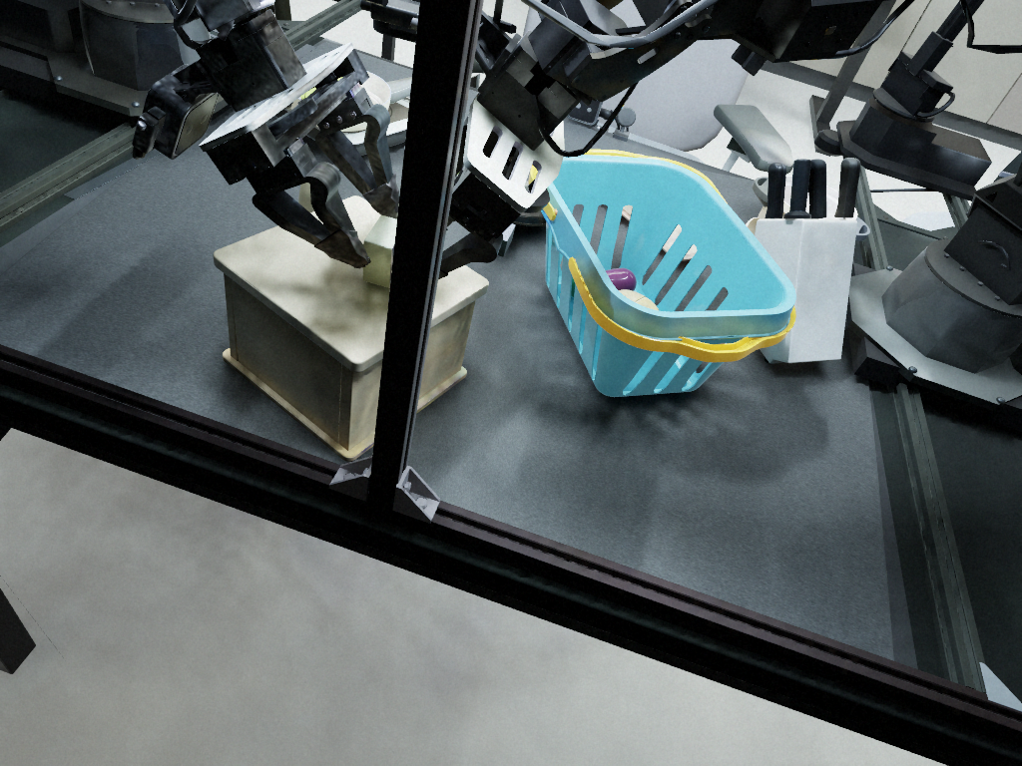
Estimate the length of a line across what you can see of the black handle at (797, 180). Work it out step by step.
Actual size ≈ 5.6 cm
Opposite edges: (797, 159), (797, 219)
Size in the image = 219 − 159 = 60 px
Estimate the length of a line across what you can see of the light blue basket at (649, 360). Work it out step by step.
Actual size ≈ 18.7 cm
Opposite edges: (557, 309), (739, 218)
Size in the image = √((739 − 557)² + (309 − 218)²) = 203 px
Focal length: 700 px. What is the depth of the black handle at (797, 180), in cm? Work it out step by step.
Distance from the camera = focal length × actual size ÷ size in the image = 700 × 5.6 ÷ 60 = 65.3 cm
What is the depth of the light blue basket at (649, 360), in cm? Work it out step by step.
Distance from the camera = focal length × actual size ÷ size in the image = 700 × 18.7 ÷ 203 = 64.5 cm
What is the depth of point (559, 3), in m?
0.361
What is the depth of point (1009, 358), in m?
0.750
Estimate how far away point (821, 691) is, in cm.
48.1
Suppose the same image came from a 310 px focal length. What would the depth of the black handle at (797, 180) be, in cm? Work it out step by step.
Distance from the camera = focal length × actual size ÷ size in the image = 310 × 5.6 ÷ 60 = 28.9 cm
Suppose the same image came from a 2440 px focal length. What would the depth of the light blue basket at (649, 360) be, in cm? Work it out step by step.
Distance from the camera = focal length × actual size ÷ size in the image = 2440 × 18.7 ÷ 203 = 224.8 cm
